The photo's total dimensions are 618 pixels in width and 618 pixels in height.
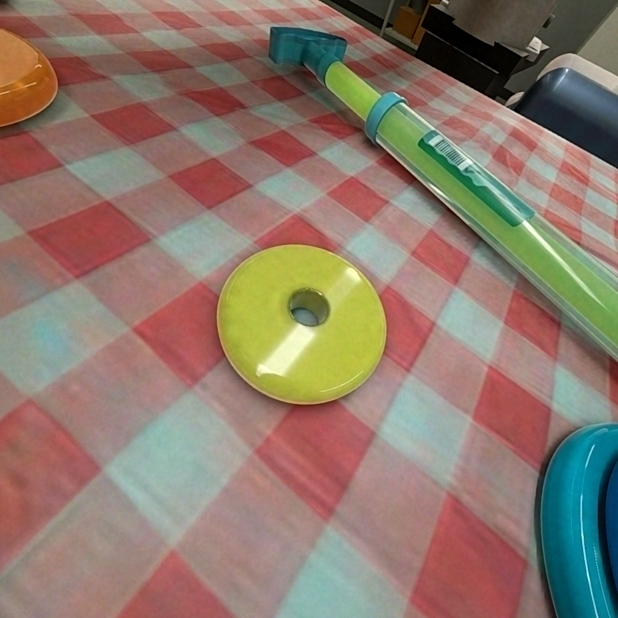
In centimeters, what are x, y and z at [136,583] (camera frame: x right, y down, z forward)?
(-4.4, 7.0, 6.4)

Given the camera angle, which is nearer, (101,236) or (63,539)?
(63,539)

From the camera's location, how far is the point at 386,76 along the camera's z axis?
0.269m

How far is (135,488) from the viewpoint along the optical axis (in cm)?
7.2

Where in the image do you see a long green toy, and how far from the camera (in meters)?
(416, 149), 0.163 meters

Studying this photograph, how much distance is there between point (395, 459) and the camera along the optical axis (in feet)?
0.298

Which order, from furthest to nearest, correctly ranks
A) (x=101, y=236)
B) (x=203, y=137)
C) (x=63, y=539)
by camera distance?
(x=203, y=137), (x=101, y=236), (x=63, y=539)

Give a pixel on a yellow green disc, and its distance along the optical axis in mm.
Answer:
(319, 359), 85 mm

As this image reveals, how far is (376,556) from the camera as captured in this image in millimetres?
76

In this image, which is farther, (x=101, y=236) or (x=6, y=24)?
(x=6, y=24)

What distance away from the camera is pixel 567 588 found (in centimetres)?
7.5

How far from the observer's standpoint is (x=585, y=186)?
248mm

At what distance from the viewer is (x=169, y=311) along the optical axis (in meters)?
0.098

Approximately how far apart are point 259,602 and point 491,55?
2.115 feet

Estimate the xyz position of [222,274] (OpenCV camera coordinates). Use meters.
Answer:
(-0.038, -0.015, 0.110)

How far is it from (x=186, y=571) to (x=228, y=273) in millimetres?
97

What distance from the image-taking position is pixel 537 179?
0.233 m

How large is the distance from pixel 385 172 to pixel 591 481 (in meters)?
0.189

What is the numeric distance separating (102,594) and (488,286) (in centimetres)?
19.7
